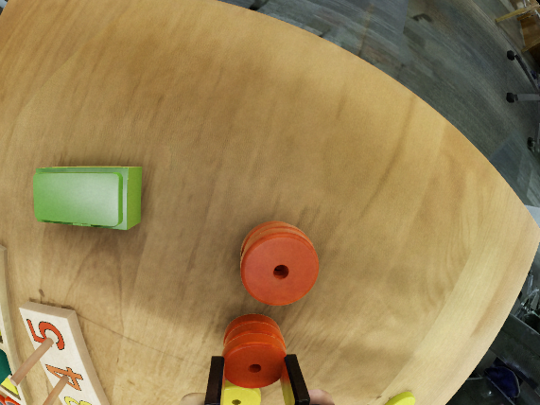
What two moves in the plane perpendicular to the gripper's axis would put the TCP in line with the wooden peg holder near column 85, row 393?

Move 5.5 in left and 2.8 in down.

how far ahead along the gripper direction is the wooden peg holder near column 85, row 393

Around 0.6 in to go.

